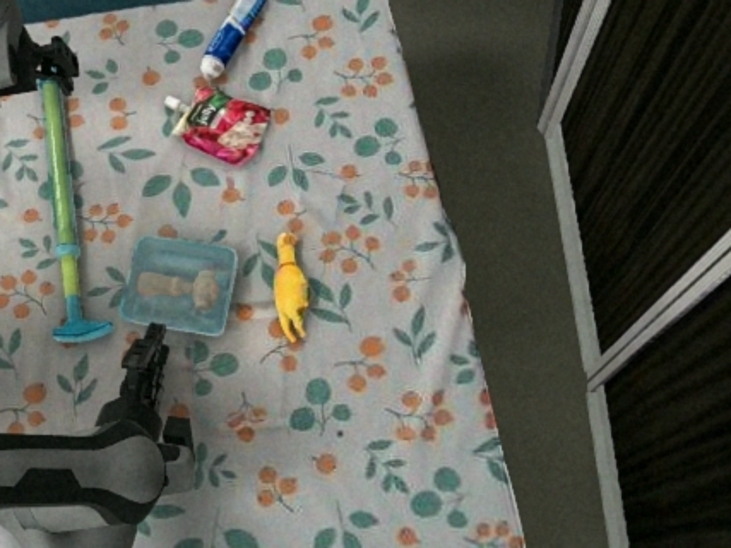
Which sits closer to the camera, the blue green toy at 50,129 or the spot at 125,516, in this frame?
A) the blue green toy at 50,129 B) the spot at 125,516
B) the spot at 125,516
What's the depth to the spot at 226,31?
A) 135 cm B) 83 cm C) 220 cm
A) 135 cm
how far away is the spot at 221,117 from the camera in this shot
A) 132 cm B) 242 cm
A) 132 cm
